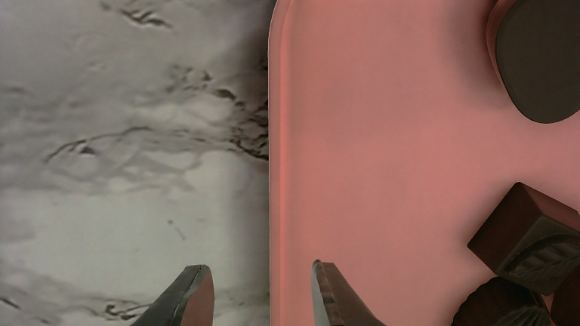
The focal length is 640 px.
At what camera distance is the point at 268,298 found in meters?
0.208

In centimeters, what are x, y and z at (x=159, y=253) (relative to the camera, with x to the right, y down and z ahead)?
(-3.9, 2.7, 19.4)

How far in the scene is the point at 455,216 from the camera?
7.82 inches

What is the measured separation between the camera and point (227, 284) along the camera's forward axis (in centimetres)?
20.3

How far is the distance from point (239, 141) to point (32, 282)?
7.7cm

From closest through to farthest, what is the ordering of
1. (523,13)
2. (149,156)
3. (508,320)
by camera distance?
1. (523,13)
2. (149,156)
3. (508,320)

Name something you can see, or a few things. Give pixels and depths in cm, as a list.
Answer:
- dark square chocolate [522, 222]: 18.8 cm

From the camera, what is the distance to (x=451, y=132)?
184 millimetres

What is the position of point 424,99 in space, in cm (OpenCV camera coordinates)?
(3.7, -1.8, 17.8)

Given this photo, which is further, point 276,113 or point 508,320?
point 508,320

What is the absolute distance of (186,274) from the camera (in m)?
0.137

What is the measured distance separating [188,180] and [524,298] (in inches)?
4.40

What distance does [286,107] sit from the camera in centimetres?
17.1

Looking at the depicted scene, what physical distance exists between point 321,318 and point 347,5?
0.081 metres

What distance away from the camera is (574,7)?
0.512ft

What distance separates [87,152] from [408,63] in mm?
90

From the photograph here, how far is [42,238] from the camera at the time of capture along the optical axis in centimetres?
18.6

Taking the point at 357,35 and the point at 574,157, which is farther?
the point at 574,157
